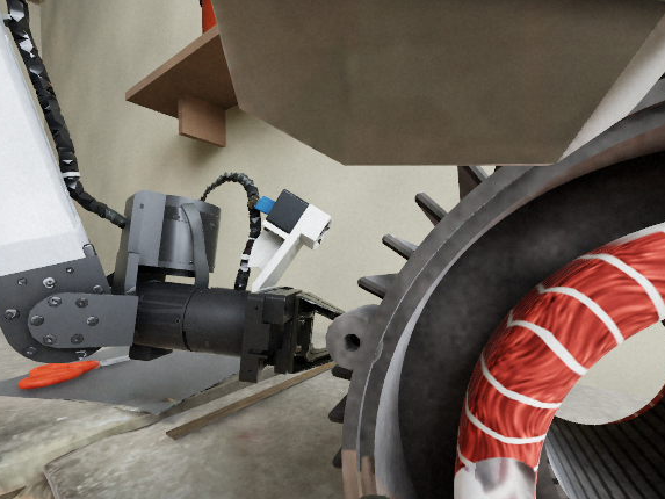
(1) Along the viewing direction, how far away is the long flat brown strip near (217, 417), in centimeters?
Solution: Approx. 38.9 cm.
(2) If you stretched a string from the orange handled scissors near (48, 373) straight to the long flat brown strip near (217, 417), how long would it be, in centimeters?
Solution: Approx. 29.7 cm.
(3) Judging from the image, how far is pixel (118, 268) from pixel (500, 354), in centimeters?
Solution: Approx. 27.9 cm.
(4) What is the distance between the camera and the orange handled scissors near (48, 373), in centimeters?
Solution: Approx. 48.0 cm.
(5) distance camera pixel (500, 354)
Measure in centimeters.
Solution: Approx. 9.4 cm.
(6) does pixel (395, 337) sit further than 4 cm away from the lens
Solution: Yes.
